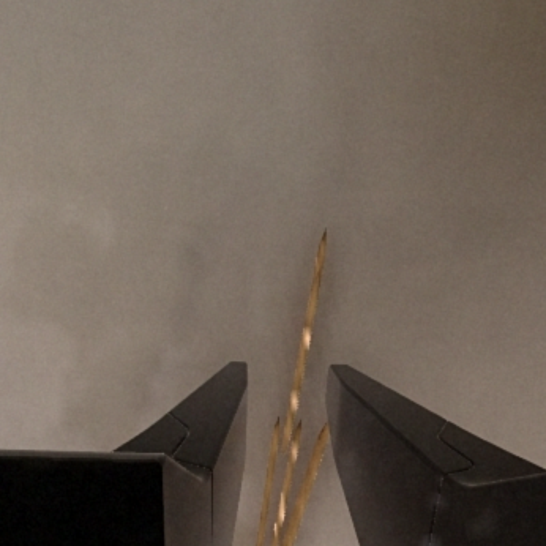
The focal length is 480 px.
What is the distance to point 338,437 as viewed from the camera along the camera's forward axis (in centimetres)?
9.6

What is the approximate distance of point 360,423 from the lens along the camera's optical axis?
0.084 m

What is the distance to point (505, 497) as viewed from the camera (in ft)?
0.155

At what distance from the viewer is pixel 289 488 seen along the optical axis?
15.2 cm

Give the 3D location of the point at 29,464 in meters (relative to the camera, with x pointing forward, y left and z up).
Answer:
(0.034, 0.018, -0.015)

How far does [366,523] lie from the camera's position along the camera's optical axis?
0.081 meters

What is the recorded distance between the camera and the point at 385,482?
0.243 feet

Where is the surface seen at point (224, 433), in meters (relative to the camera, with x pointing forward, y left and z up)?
(0.067, 0.007, -0.024)

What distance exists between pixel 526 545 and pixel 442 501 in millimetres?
14

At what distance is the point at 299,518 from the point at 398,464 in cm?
9.9

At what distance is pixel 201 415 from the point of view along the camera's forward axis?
7.3 cm

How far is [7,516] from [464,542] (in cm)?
4.8

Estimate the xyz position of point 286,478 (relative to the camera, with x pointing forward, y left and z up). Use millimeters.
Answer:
(151, -4, -68)

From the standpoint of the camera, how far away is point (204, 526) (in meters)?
0.053

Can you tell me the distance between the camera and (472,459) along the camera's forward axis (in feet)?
0.207
